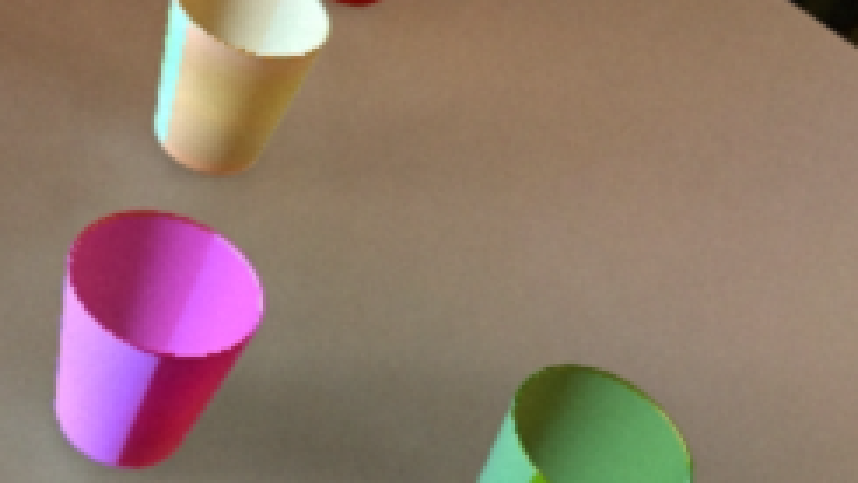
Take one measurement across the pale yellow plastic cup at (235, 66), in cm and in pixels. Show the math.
Actual size ≈ 6.6 cm
Endpoints: (165, 57), (307, 76)
Apparent size = √((307 - 165)² + (76 - 57)²) = 143 px
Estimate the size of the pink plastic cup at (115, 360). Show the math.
Actual size ≈ 9.9 cm
Endpoints: (66, 434), (206, 225)
Apparent size = √((206 - 66)² + (434 - 225)²) = 252 px
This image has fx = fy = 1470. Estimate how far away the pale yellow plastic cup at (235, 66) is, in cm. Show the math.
Distance from the camera = focal length · actual size / apparent size = 1470 · 6.6 / 143 = 67.8 cm
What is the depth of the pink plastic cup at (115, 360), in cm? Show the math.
Distance from the camera = focal length · actual size / apparent size = 1470 · 9.9 / 252 = 57.8 cm
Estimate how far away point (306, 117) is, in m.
0.777
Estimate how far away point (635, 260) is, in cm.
78.3
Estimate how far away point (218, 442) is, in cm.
61.8
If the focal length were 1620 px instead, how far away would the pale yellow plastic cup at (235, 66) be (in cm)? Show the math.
Distance from the camera = focal length · actual size / apparent size = 1620 · 6.6 / 143 = 74.8 cm
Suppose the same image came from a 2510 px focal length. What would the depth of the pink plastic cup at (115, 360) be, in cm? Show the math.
Distance from the camera = focal length · actual size / apparent size = 2510 · 9.9 / 252 = 98.6 cm
